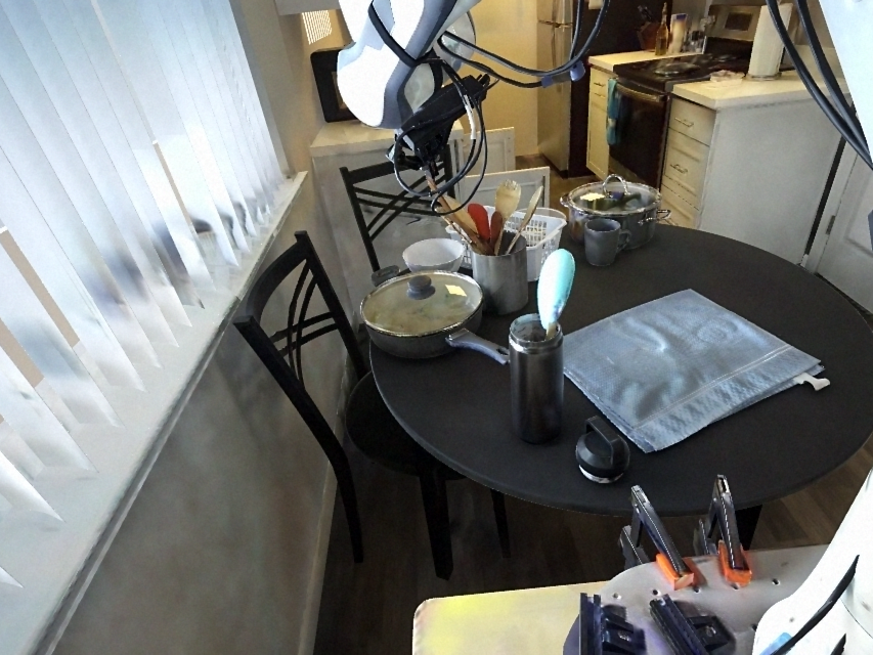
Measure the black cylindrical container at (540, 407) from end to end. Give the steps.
True size ~ 22.0 cm
Opposite edges: (536, 313), (536, 445)
Size in pixels = 445 - 313 = 132 px
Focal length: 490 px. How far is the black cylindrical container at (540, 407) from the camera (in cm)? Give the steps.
Distance = focal length * true size / size in pixels = 490 * 22.0 / 132 = 81.7 cm
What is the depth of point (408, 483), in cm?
171.4
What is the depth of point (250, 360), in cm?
117.4
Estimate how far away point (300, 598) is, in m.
1.29
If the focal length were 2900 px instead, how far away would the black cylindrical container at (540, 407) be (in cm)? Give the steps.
Distance = focal length * true size / size in pixels = 2900 * 22.0 / 132 = 483.3 cm
